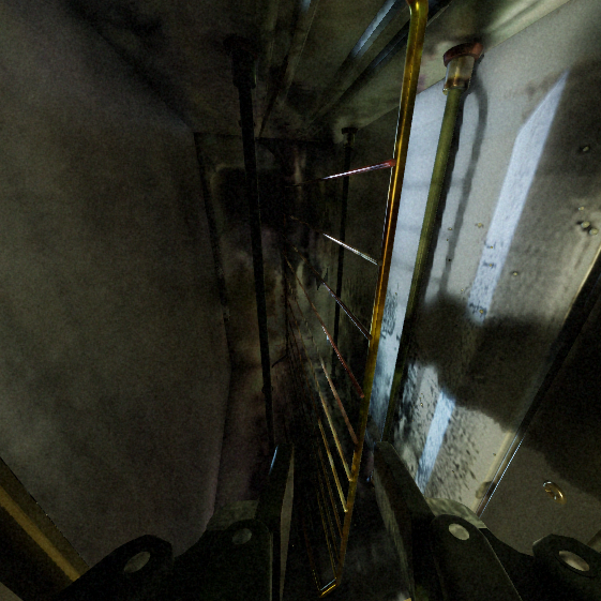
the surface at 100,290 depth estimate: 4 inches.
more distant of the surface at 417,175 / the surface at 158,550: The surface at 417,175.
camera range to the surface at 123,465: 4 inches.
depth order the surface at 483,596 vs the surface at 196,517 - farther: The surface at 196,517.
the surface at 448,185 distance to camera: 5 inches.
